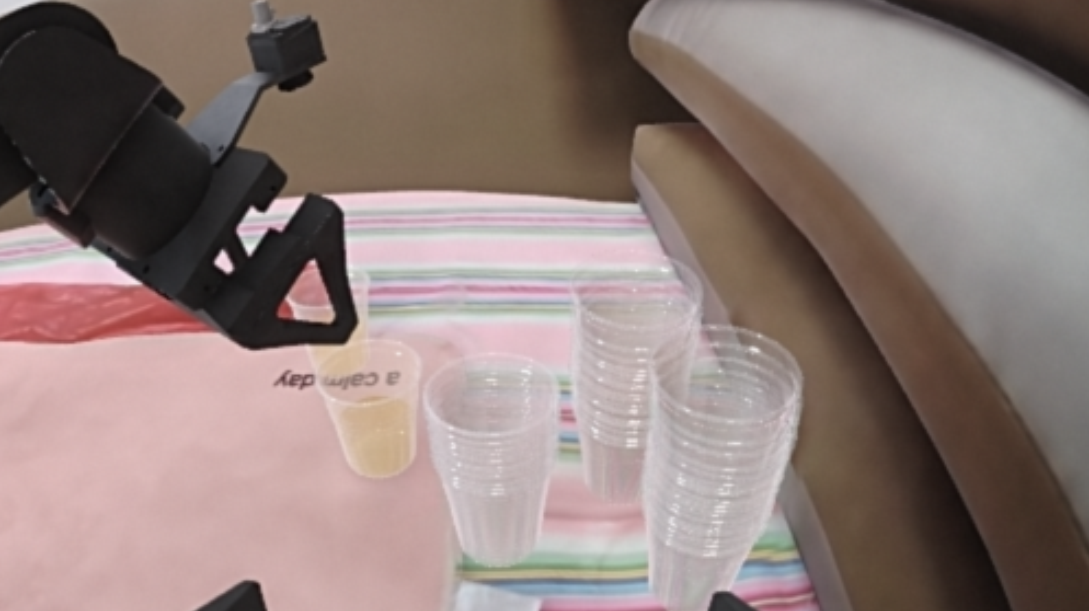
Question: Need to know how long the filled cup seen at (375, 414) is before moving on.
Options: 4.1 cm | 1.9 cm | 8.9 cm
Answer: 8.9 cm

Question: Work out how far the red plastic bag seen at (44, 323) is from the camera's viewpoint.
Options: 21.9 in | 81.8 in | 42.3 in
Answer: 21.9 in

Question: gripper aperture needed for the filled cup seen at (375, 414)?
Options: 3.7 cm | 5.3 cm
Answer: 5.3 cm

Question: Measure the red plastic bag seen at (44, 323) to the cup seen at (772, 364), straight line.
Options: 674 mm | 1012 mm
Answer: 674 mm

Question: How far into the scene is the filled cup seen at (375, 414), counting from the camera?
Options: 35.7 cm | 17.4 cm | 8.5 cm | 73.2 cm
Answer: 35.7 cm

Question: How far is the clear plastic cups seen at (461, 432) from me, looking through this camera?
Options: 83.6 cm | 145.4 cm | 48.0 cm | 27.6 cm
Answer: 27.6 cm

